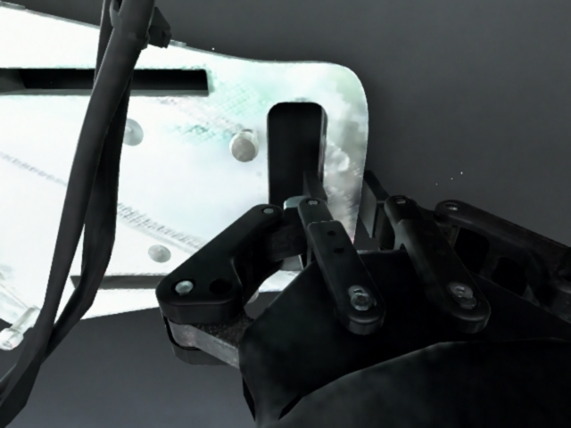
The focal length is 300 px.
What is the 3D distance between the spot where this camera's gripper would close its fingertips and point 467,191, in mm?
82

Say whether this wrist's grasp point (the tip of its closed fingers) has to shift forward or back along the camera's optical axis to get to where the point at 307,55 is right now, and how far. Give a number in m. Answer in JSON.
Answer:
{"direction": "back", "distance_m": 0.026}

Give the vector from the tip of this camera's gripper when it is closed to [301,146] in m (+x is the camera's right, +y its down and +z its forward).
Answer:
(-0.020, -0.021, -0.004)

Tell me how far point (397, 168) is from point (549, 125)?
0.270ft

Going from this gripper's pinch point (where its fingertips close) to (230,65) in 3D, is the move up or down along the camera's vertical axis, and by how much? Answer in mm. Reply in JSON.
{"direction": "up", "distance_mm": 46}

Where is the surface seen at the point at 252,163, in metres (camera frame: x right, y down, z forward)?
(-0.016, -0.025, 0.146)

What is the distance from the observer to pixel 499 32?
140 millimetres

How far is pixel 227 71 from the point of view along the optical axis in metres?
0.126

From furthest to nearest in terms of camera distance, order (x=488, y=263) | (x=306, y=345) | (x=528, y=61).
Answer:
(x=528, y=61)
(x=488, y=263)
(x=306, y=345)

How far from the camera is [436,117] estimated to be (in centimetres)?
15.9

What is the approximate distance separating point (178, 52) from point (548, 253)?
0.493 ft

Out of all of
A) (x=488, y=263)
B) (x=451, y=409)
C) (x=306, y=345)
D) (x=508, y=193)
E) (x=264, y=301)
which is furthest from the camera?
(x=264, y=301)

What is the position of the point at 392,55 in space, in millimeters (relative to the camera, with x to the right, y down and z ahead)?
(52, -77, 144)

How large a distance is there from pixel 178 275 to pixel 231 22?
117mm

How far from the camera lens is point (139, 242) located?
167mm

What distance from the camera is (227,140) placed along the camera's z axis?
0.140 m

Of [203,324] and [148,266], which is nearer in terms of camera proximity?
[203,324]

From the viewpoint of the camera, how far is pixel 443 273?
0.079m

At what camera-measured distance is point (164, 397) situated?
27.9 cm

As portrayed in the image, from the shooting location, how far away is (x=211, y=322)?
80 mm

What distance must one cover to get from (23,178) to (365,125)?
16.9 cm

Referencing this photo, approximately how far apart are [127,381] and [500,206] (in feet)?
1.068

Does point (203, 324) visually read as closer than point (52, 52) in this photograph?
Yes

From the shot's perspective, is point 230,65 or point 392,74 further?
point 392,74

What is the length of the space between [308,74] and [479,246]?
9.9 centimetres

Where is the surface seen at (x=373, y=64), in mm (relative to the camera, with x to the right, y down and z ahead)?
(43, -73, 146)

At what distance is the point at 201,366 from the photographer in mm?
258
